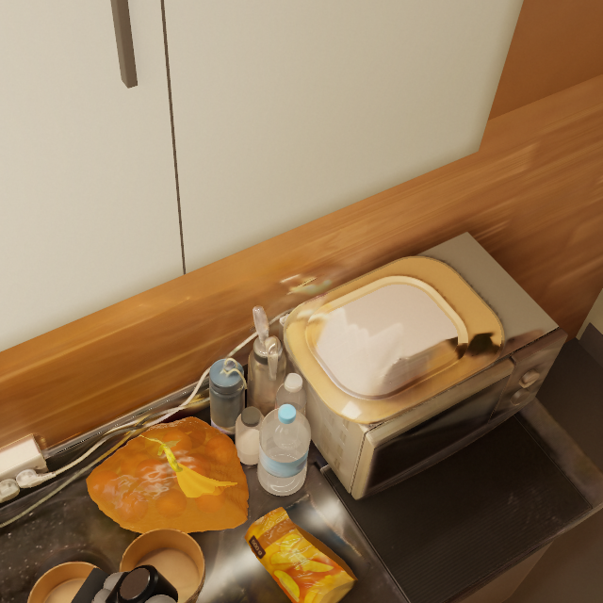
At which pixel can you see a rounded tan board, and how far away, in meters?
(463,300), 1.551 meters

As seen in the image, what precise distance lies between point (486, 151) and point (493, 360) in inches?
16.46

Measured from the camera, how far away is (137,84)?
2.369 feet

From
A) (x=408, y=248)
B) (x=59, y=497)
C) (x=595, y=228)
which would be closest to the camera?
(x=59, y=497)

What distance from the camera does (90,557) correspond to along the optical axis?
4.843ft

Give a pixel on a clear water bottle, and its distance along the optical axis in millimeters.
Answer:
(274, 456), 1447 millimeters

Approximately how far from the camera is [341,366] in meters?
1.438

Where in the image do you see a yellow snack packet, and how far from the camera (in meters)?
(317, 562), 1.434 meters

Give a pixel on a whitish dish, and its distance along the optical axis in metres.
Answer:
(391,333), 1.489 metres

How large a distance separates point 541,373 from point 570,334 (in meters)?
1.206

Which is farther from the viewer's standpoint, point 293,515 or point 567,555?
point 567,555

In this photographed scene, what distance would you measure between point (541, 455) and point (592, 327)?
1.144 m

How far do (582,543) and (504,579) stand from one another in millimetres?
546

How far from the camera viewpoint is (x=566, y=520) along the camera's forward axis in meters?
1.567

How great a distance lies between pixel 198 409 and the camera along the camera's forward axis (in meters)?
1.663

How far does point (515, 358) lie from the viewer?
1.482 metres

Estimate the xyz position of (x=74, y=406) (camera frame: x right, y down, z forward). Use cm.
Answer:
(-39.8, 18.4, 145.8)

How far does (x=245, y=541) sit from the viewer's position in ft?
4.957

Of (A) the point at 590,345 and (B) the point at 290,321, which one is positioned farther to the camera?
(A) the point at 590,345

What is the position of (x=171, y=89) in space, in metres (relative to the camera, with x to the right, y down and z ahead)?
(-0.120, -0.195, 0.765)

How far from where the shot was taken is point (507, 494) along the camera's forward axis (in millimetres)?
1593
